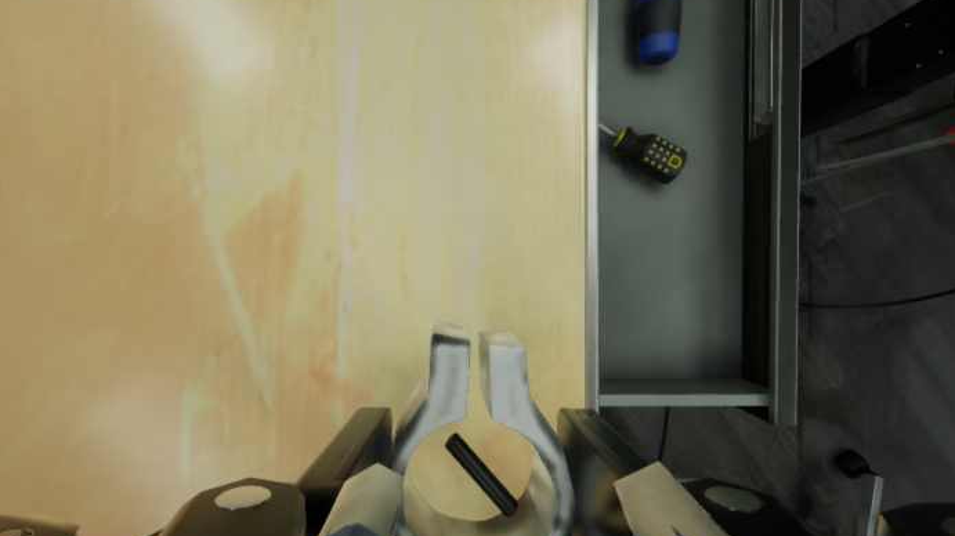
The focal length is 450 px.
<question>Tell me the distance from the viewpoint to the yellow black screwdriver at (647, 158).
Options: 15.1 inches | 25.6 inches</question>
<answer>15.1 inches</answer>
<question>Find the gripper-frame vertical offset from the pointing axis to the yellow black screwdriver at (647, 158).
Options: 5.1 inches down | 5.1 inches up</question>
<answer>5.1 inches up</answer>
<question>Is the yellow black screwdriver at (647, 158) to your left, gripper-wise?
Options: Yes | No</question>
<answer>No</answer>
